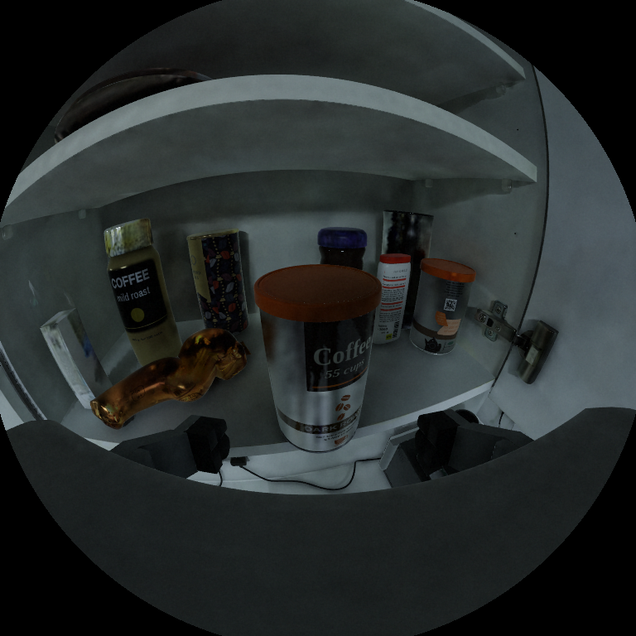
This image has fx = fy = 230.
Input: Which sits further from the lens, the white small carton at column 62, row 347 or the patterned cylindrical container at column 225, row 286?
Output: patterned cylindrical container
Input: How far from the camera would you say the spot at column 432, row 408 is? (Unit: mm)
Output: 206
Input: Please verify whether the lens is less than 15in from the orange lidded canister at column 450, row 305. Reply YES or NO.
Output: YES
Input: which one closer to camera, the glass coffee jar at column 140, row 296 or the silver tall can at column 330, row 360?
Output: silver tall can
